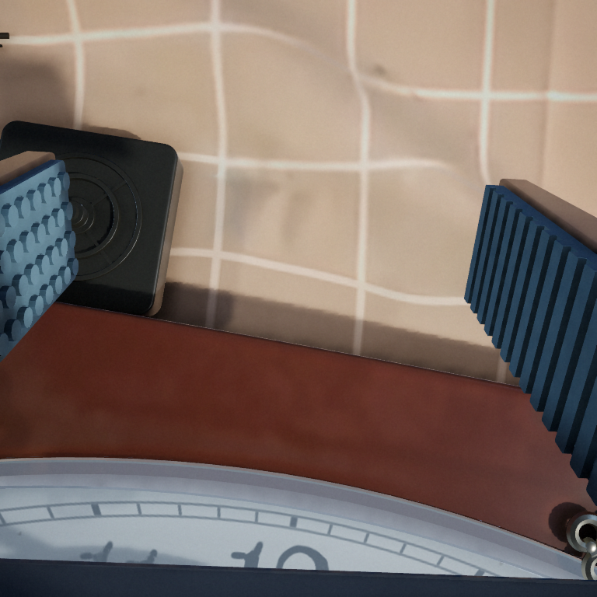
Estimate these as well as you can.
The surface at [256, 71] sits 20 centimetres from the camera.
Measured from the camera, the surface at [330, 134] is 20 centimetres away.
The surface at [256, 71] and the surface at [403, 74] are 5 centimetres apart.
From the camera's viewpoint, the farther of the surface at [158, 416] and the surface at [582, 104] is the surface at [582, 104].
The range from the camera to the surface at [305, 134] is 20 centimetres.
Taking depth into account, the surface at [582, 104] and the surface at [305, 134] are 10 centimetres apart.
